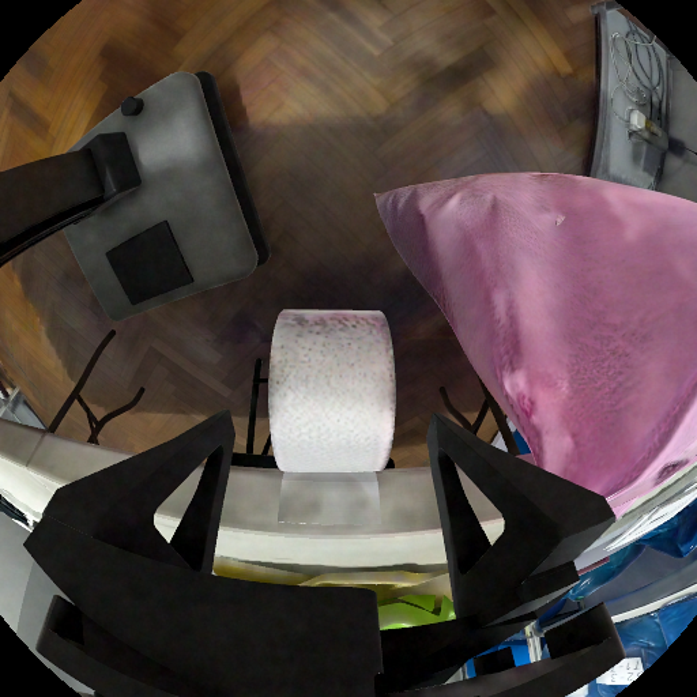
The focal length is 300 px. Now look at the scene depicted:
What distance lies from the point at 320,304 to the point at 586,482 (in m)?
0.79

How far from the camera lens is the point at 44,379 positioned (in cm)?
103.1

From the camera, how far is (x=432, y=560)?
163 mm

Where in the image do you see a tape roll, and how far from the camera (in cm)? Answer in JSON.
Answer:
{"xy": [351, 433], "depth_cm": 11.4}

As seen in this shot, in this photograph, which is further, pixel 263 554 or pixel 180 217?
pixel 180 217

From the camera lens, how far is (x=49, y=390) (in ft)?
3.55

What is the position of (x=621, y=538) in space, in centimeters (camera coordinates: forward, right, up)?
(21.7, 35.0, -24.3)

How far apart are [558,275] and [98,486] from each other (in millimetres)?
254

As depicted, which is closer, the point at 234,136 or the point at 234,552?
the point at 234,552

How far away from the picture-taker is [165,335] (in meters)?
0.90

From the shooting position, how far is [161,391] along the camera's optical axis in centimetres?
106.2

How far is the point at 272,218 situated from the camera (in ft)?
2.27

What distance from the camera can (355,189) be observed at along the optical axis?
0.66m

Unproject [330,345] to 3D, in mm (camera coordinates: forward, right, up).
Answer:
(119, -7, 1)

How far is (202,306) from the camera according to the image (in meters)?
0.84

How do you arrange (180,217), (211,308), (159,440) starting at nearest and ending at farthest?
(180,217)
(211,308)
(159,440)

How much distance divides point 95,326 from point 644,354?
1.34m

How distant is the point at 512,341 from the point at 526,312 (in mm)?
22
